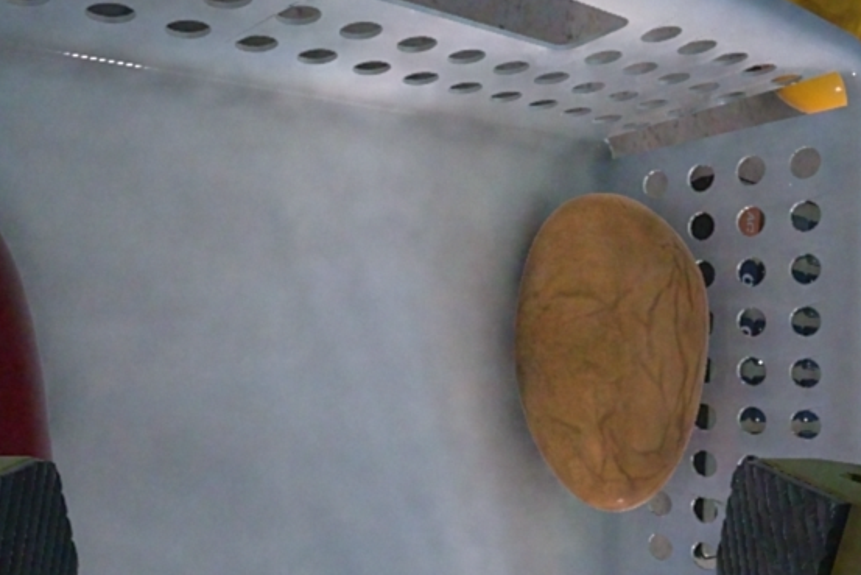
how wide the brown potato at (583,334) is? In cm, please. About 5.4 cm, judging by the image.
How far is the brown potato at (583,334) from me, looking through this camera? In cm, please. Its depth is about 22.6 cm.
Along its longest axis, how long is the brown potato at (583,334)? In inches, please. About 3.5 in.
